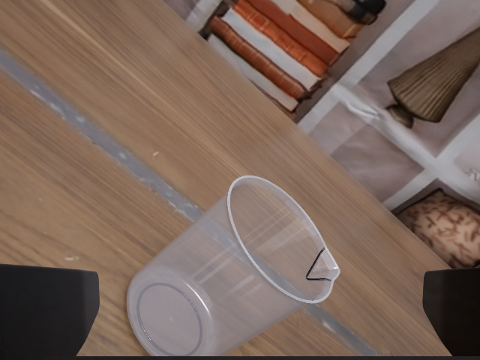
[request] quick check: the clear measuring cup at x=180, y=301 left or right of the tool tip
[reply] Going by the photo, left.
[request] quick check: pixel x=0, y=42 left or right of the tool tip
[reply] Going by the photo, left.
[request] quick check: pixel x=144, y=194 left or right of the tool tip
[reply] Going by the photo, left.
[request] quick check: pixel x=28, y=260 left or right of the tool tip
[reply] Going by the photo, left.
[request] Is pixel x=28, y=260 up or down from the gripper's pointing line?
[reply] For pointing at pixel x=28, y=260, the required vertical shift in gripper coordinates is down.
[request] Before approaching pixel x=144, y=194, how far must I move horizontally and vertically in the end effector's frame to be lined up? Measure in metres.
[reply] Go 0.071 m to the left and 0.019 m down.
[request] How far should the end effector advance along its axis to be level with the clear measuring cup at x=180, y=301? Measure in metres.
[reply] Something like 0.123 m.
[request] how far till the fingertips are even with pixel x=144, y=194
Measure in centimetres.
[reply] Looks like 23.3 cm.
